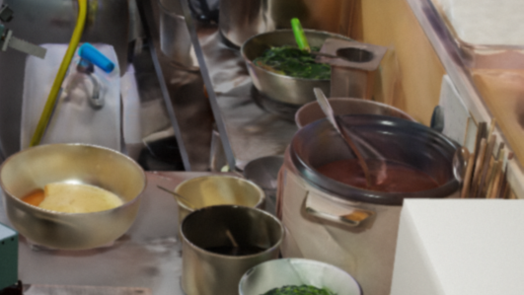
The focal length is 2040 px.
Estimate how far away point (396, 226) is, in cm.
286.1
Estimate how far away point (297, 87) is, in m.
3.524
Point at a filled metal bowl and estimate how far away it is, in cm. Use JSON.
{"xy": [78, 203], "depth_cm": 303.3}
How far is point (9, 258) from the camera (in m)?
2.709
